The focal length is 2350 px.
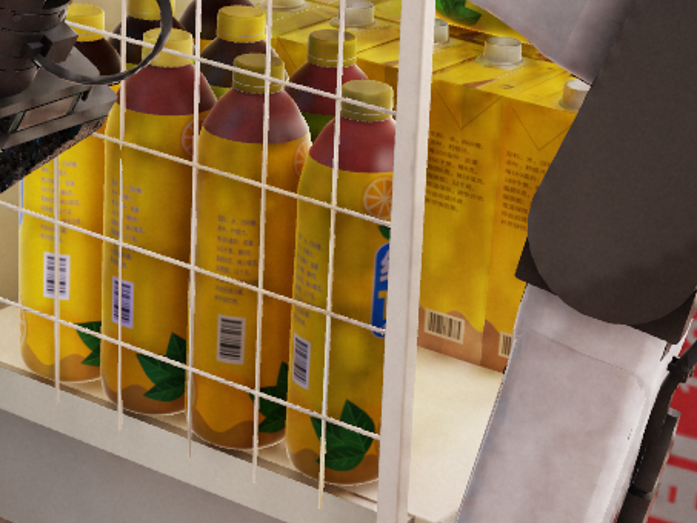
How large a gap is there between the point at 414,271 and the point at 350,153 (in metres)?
0.081

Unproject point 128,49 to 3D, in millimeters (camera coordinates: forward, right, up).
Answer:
(1532, -143, 138)

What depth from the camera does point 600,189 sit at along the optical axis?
786mm

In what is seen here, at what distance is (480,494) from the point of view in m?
0.867

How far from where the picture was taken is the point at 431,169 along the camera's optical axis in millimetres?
1596

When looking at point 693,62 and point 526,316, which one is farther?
point 526,316

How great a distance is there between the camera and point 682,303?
788 millimetres

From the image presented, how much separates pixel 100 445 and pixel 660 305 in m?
0.798

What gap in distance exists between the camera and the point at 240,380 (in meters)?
1.448

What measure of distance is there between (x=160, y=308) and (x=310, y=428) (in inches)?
5.14

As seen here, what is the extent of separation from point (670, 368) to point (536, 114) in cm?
70.6

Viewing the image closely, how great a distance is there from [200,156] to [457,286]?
26.7cm

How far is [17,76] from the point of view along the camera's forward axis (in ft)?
2.974

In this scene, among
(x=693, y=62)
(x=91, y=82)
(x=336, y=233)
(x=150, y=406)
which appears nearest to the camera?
(x=693, y=62)

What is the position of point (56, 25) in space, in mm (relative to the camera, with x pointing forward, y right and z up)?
(902, -112, 91)

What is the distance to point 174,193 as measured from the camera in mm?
1449

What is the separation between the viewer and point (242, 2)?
160.3 centimetres

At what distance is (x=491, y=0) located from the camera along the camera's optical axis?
31.56 inches

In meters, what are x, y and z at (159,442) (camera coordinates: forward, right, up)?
(1.503, -0.121, -0.116)

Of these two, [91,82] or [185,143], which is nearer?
[91,82]

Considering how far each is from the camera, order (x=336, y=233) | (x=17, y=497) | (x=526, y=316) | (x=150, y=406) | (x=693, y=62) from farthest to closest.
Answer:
(x=17, y=497) → (x=150, y=406) → (x=336, y=233) → (x=526, y=316) → (x=693, y=62)

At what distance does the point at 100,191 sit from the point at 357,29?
10.56 inches

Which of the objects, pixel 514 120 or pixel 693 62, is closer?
pixel 693 62
